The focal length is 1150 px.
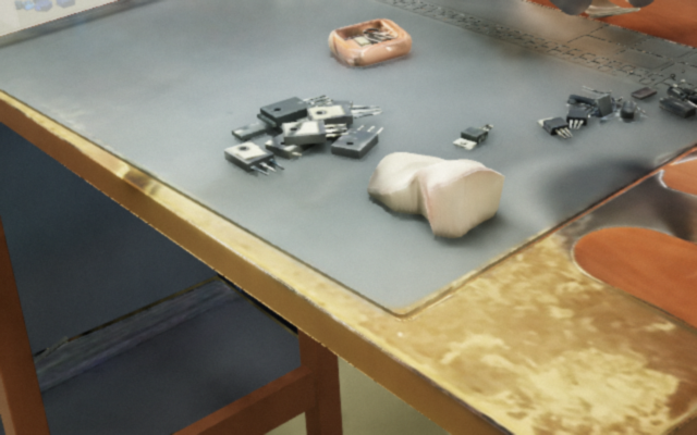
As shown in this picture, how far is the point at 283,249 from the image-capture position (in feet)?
1.587

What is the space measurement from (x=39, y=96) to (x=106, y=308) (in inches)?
44.79

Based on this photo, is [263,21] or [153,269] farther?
[153,269]

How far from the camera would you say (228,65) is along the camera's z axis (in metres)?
0.667

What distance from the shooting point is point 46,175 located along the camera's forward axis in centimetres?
159.4

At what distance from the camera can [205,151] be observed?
22.40 inches

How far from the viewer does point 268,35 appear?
2.319 ft

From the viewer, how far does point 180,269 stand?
1804 mm

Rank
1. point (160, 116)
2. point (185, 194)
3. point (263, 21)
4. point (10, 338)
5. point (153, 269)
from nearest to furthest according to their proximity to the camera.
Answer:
point (185, 194) < point (160, 116) < point (263, 21) < point (10, 338) < point (153, 269)

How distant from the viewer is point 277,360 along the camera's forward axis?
5.413ft

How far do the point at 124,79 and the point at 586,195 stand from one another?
0.928 ft

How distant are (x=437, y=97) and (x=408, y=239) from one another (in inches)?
5.86

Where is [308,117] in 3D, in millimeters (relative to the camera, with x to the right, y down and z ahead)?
(-20, -50, 579)

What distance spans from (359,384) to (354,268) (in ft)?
3.818

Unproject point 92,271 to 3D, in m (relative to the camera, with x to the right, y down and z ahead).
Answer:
(-0.380, 0.080, 1.701)

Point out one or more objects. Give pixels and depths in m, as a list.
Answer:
- large transistor [333,113]: 0.574 m

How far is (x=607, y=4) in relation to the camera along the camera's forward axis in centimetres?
66.3

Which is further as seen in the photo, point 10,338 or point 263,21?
point 10,338
